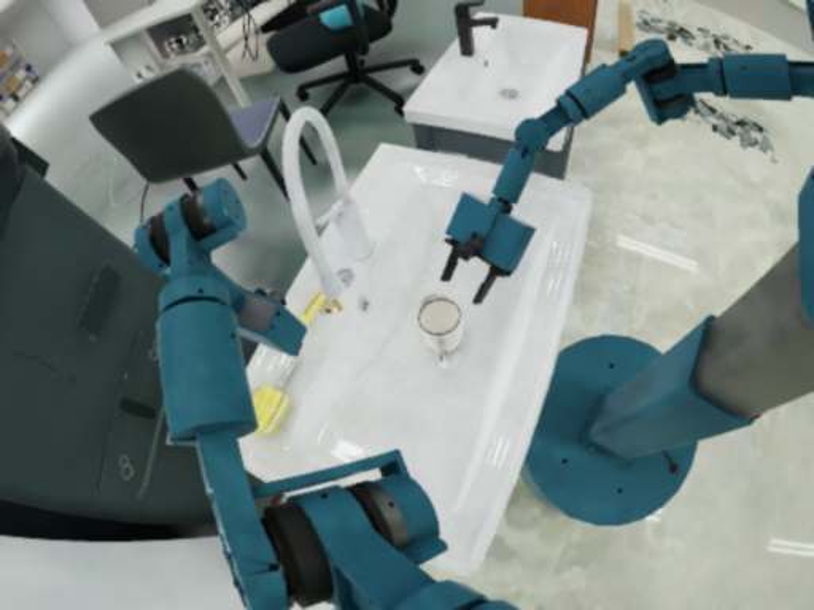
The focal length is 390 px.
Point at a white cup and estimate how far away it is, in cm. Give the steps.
Position in the image: (442, 328)
Opposite edges: (430, 301), (454, 349)
Apparent span = √((454 − 430)² + (349 − 301)²) = 54 px
True span ≈ 10.2 cm
Distance from the camera = focal length × true span ÷ apparent span = 390 × 10.2 ÷ 54 = 73.7 cm
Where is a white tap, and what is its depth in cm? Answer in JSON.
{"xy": [350, 235], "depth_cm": 65.0}
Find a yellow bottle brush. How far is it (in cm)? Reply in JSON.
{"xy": [277, 402], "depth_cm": 57.4}
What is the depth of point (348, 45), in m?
1.252
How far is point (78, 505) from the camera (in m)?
0.423
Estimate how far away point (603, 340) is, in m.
1.056
